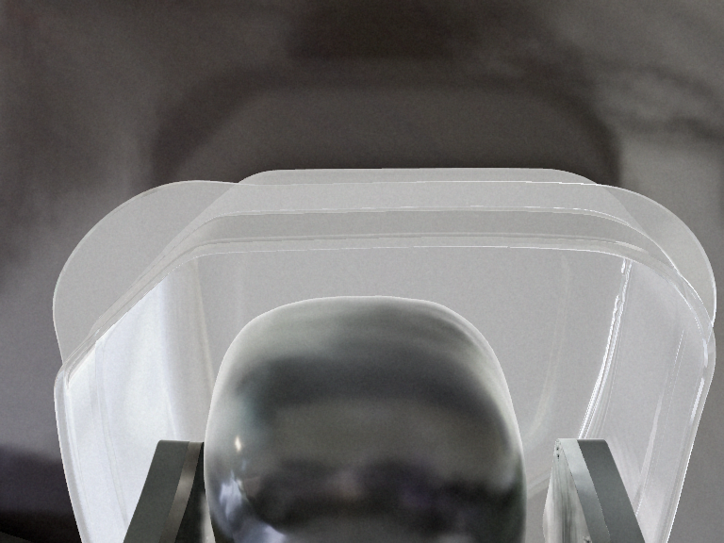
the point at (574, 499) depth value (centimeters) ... 11
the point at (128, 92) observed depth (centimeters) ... 12
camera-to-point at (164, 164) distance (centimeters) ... 12
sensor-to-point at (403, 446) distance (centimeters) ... 10
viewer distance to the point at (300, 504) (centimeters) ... 10
